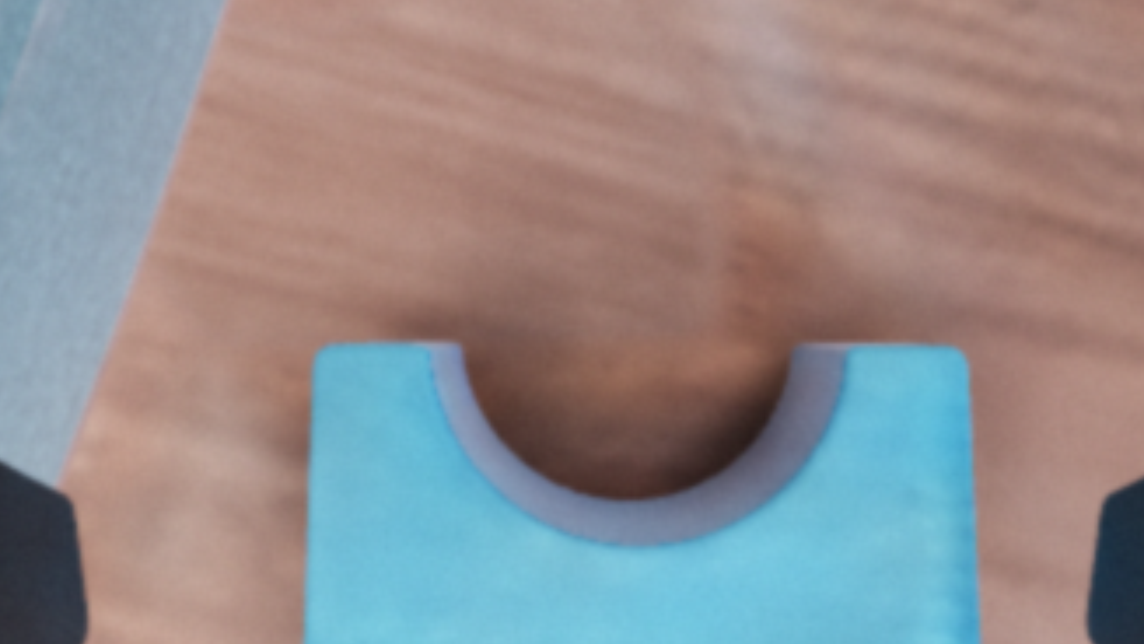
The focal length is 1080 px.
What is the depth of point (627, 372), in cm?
13.1
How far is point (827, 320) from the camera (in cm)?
13.2
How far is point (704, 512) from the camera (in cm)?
11.1
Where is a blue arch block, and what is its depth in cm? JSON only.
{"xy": [802, 572], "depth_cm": 10.0}
